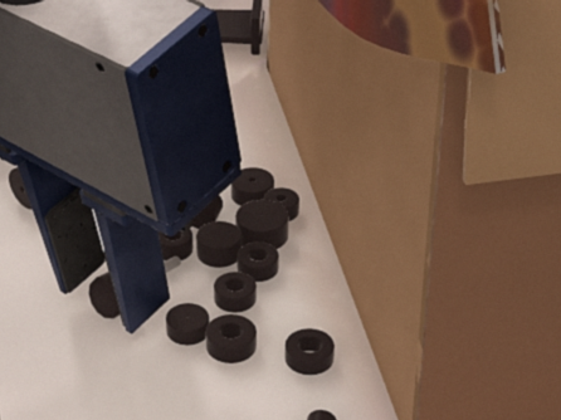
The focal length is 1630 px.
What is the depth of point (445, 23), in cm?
53.4
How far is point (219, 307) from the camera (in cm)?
76.4
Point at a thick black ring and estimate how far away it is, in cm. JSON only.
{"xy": [263, 268], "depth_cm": 77.3}
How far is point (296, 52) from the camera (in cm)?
83.7
